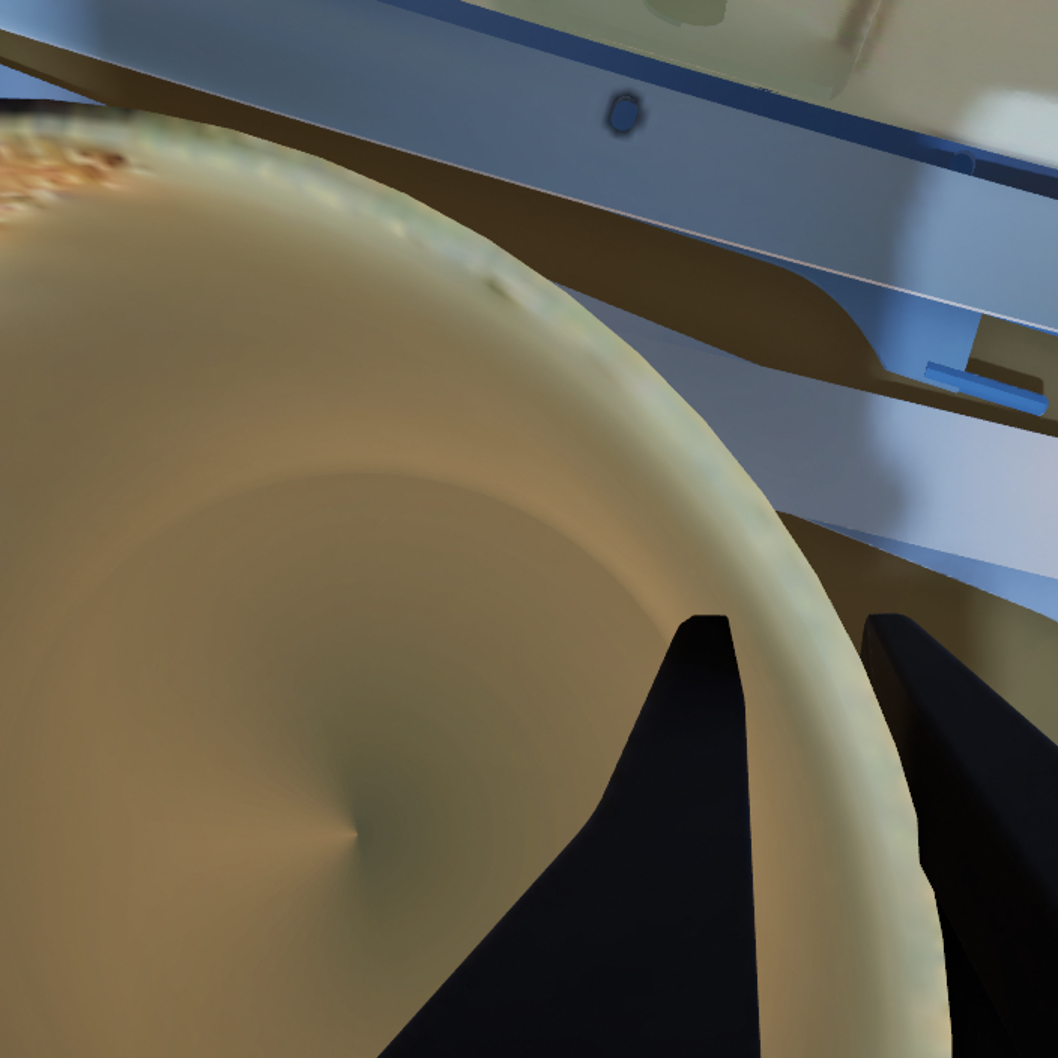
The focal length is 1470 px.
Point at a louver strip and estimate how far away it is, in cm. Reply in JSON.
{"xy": [480, 102], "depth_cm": 30.6}
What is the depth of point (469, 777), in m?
0.21
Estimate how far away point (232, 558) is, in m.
0.21
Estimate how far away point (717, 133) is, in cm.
30.4
